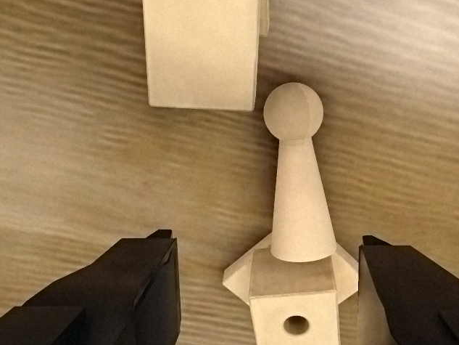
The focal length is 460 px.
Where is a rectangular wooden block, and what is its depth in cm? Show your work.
Pixel: (199, 41)
Endpoints: (143, 8), (260, 8)
Apparent span = 260 - 143 = 117 px
Actual span ~ 2.8 cm
Distance from the camera = focal length * actual span / apparent span = 460 * 2.8 / 117 = 11.0 cm
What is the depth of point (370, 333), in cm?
8.0
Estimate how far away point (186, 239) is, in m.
0.193
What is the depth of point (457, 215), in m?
0.188
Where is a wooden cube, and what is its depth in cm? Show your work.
Pixel: (280, 298)
Endpoints: (249, 304), (337, 296)
Apparent span = sqrt((337 - 249)**2 + (304 - 296)**2) = 88 px
Actual span ~ 3.1 cm
Distance from the camera = focal length * actual span / apparent span = 460 * 3.1 / 88 = 16.2 cm
